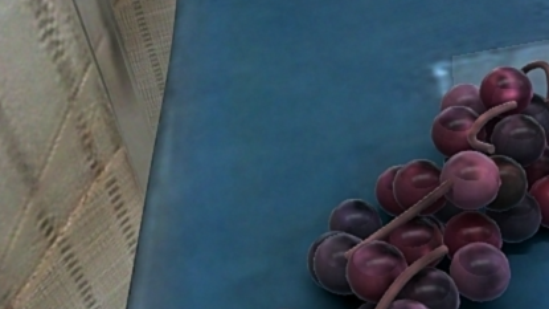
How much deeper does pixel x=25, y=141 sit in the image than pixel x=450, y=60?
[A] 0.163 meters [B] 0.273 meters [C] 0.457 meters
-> B
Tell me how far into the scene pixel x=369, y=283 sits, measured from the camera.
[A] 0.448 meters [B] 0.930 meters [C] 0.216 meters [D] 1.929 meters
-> C
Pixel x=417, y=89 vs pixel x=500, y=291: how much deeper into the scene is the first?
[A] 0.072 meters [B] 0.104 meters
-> B
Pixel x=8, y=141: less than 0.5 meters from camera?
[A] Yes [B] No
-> B
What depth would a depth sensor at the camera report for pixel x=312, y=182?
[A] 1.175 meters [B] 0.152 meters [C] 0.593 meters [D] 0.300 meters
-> D
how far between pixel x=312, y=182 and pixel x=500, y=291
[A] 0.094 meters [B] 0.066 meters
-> A
